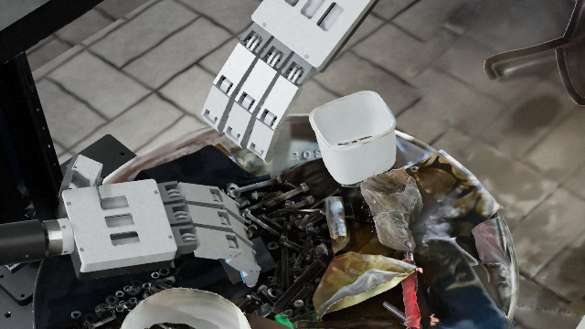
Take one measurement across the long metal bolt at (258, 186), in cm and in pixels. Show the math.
Real size ≈ 7.1 cm
Opposite edges: (226, 191), (279, 183)
Size in pixels = √((279 - 226)² + (191 - 183)²) = 54 px
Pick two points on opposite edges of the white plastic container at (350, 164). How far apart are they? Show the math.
Real size ≈ 10.6 cm
Opposite edges: (320, 150), (395, 123)
Size in pixels = √((395 - 320)² + (150 - 123)²) = 80 px
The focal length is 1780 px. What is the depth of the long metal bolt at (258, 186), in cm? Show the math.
Depth = focal length · real size / size in pixels = 1780 · 7.1 / 54 = 234.0 cm
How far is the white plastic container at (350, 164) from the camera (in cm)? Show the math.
Depth = focal length · real size / size in pixels = 1780 · 10.6 / 80 = 235.8 cm
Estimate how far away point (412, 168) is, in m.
2.273
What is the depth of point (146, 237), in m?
2.028
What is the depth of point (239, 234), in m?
2.122
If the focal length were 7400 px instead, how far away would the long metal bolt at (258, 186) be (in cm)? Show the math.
Depth = focal length · real size / size in pixels = 7400 · 7.1 / 54 = 973.0 cm
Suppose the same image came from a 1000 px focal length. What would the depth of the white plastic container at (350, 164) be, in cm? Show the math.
Depth = focal length · real size / size in pixels = 1000 · 10.6 / 80 = 132.5 cm
